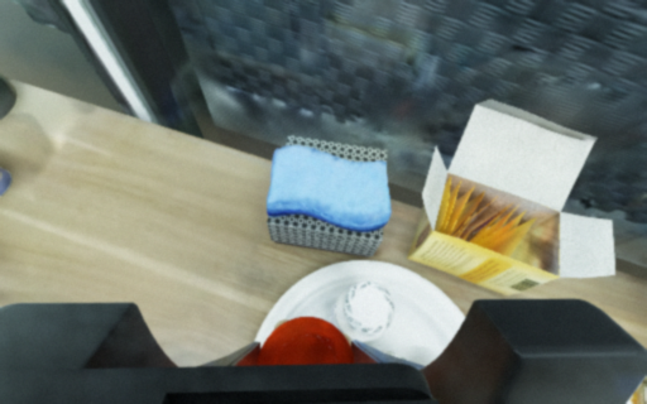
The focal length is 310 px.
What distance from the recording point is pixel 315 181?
11.41 inches

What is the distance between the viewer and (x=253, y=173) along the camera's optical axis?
0.387 meters

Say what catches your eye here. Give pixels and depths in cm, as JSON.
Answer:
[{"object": "patterned box", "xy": [295, 225], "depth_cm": 29.4}, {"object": "blue kitchen sponge", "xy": [345, 183], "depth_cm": 29.2}, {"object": "tea sachets", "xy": [494, 237], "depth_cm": 29.9}]

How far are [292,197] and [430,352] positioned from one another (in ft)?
0.658

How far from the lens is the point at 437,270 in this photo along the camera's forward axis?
344mm

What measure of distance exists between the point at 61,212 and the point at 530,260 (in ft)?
1.643

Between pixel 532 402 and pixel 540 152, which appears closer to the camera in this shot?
pixel 532 402

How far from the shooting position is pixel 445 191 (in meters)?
0.309

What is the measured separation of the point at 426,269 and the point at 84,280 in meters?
0.355

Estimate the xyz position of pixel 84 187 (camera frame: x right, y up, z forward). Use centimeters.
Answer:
(-27.7, 1.7, 36.5)

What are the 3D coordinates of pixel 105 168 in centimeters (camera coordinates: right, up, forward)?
(-26.1, 4.0, 37.8)

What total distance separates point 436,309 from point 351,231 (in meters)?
0.115

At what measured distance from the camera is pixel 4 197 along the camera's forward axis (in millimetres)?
353

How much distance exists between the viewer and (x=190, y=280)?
1.061 ft

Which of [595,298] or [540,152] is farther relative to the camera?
[595,298]

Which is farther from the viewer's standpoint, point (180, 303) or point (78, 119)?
point (78, 119)

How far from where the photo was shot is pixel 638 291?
1.141ft

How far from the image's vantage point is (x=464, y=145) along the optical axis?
0.998 feet
